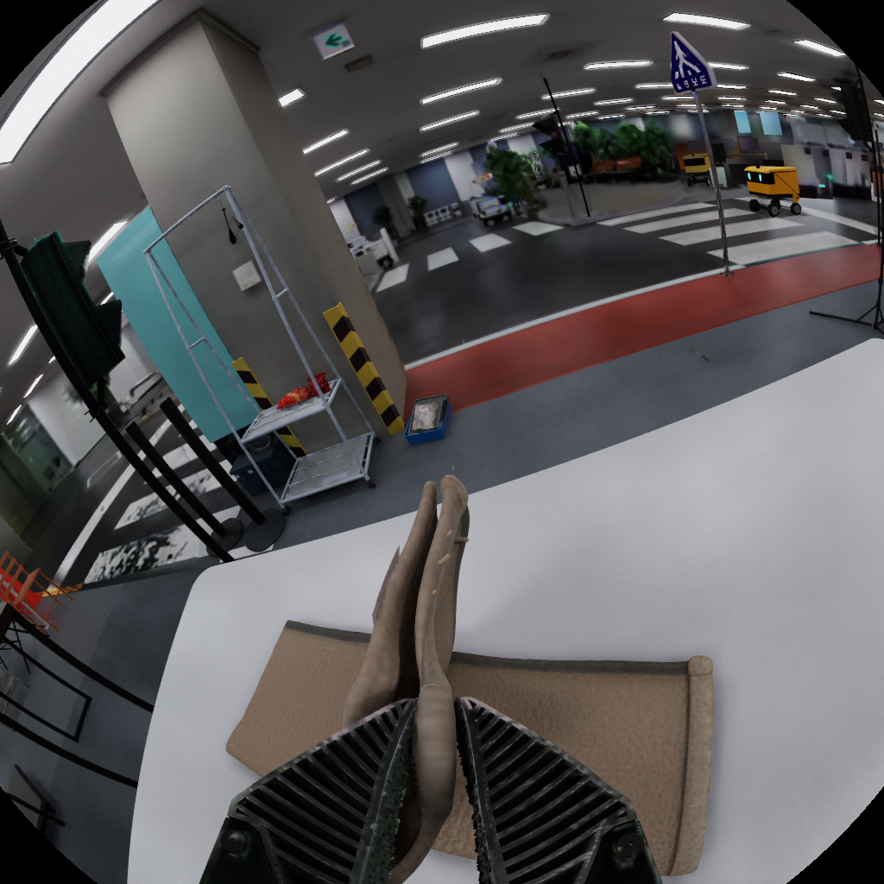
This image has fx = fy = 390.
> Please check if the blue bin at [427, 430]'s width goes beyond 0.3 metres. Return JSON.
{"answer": false}
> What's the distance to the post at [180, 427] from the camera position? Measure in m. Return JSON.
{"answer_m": 1.55}
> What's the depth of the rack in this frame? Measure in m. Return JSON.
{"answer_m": 1.97}
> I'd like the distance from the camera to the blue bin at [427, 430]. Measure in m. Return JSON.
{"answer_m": 2.01}
